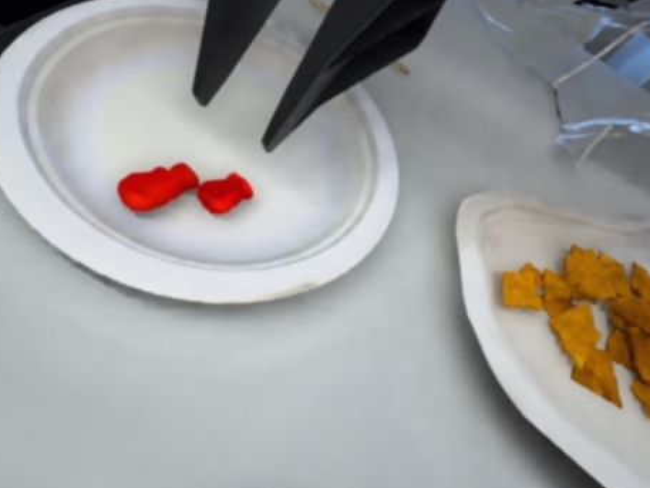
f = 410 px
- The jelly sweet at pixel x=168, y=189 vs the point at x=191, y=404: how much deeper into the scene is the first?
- 2.1 cm
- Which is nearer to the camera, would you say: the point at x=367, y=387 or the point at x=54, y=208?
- the point at x=54, y=208
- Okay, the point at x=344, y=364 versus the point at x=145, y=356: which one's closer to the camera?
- the point at x=145, y=356
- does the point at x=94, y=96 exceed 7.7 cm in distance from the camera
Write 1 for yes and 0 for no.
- 1
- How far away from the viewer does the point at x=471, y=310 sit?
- 15.2 cm
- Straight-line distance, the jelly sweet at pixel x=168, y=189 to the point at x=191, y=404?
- 7.1 cm
